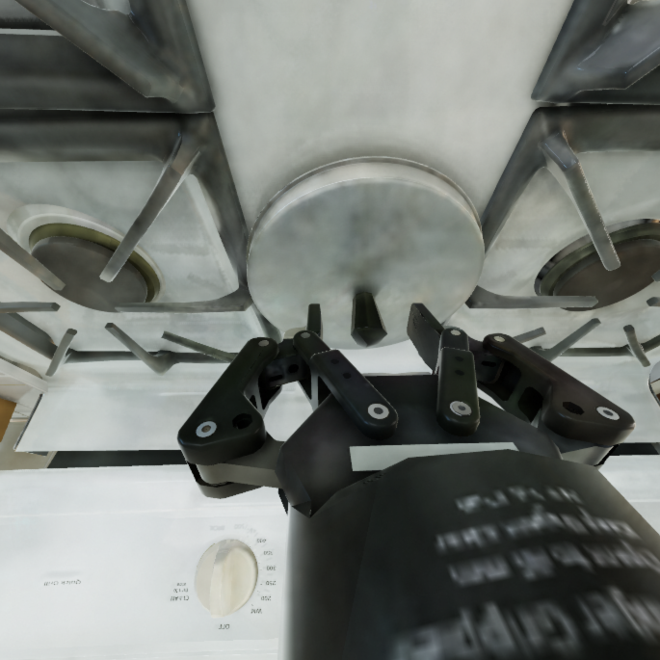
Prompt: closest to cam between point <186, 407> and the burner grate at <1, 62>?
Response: burner grate at <1, 62>

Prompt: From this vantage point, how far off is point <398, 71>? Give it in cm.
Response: 11.7

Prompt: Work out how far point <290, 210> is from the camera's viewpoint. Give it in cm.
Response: 13.5

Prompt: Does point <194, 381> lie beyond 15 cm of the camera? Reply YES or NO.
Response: YES

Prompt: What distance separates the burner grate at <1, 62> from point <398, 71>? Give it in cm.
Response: 15.9

